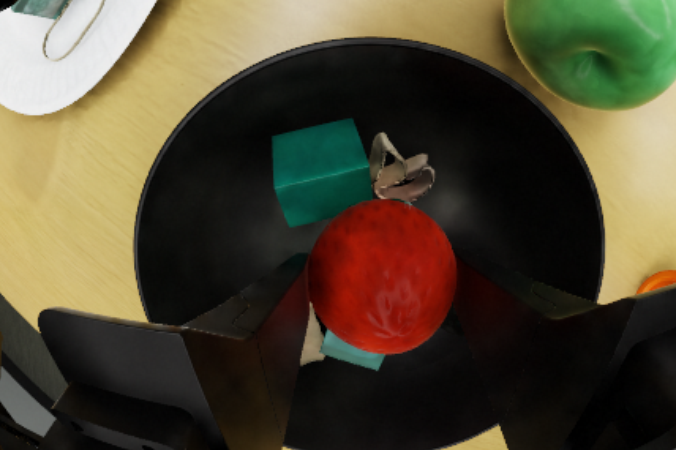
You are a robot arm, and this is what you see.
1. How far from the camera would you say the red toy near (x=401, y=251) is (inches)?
roughly 3.5 in
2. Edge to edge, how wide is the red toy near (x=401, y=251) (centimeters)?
roughly 4.1 cm
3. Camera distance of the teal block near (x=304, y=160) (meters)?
roughly 0.127 m
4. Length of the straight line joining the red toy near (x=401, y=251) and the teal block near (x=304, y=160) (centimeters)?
roughly 5.5 cm
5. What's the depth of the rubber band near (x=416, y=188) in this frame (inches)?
roughly 6.1 in
